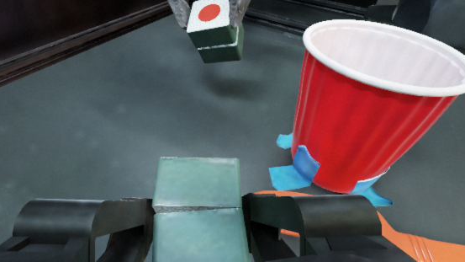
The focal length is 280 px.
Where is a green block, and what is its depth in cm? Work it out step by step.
Pixel: (206, 178)
Edges: (154, 185), (240, 180)
Size in the image = √((240 − 154)² + (185 − 180)²) = 86 px
Real size ≈ 3.7 cm
Depth = focal length × real size / size in the image = 280 × 3.7 / 86 = 12.0 cm
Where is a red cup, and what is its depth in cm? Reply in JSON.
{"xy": [341, 84], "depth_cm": 16.2}
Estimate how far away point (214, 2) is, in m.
0.233
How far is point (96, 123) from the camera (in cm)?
27.2
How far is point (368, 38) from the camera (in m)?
0.219
